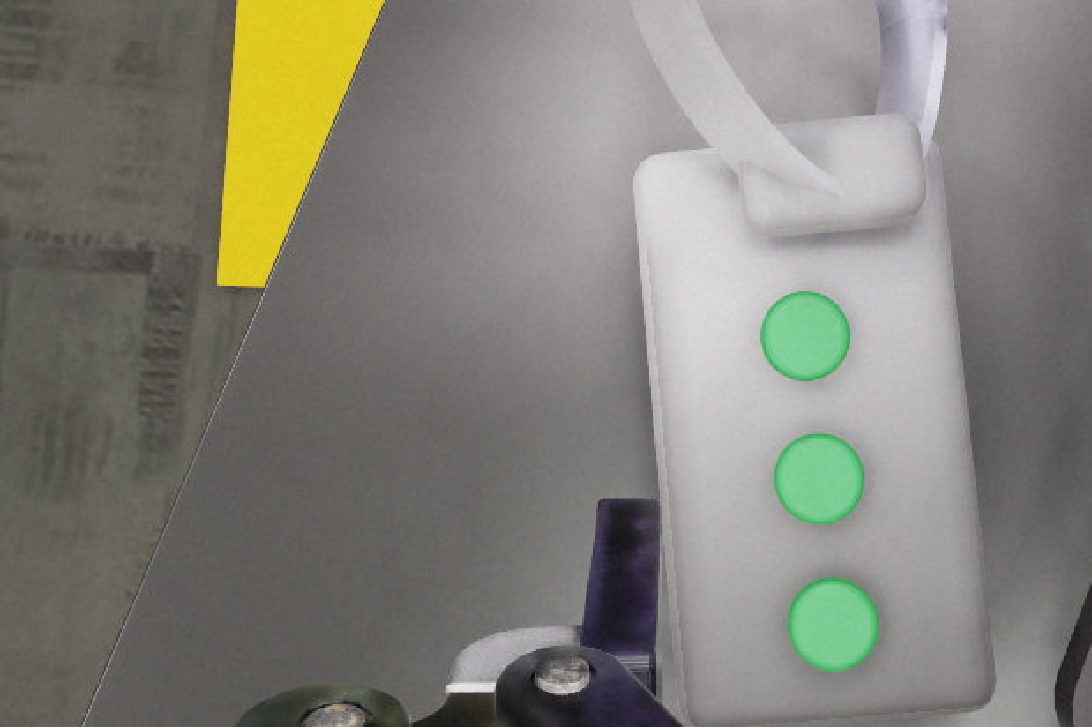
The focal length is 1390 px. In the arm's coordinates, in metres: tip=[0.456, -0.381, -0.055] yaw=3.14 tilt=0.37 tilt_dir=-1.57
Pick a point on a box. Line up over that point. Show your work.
Box: at (870, 477)
Spot straight below the gripper: (902, 519)
Gap right in the image ≈ -0.005 m
Gap up in the image ≈ 0.007 m
Image right, in the arm's axes = (cos(yaw), sin(yaw)) = (cos(3.14), sin(3.14)) = (-1.000, 0.002)
Image up, in the arm's axes = (-sin(yaw), cos(yaw)) = (-0.002, -1.000)
Move = gap right × image right + gap up × image up = -0.005 × (-1.000, 0.002) + 0.007 × (-0.002, -1.000) = (0.005, -0.007) m
New position = tip + move = (0.456, -0.381) + (0.005, -0.007) = (0.461, -0.388) m
Length of the move = √(0.005² + (-0.007)²) = 0.009 m
Lined up before moving (within 0.02 m)? 0.009 < 0.02, so yes
